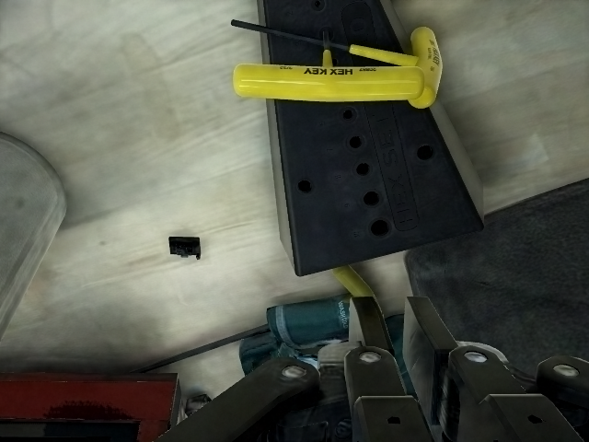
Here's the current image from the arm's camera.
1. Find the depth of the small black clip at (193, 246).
Close to 41.5 centimeters.
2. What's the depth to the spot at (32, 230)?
I'd estimate 33.3 centimeters.
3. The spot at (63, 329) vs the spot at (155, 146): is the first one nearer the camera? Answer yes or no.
No.
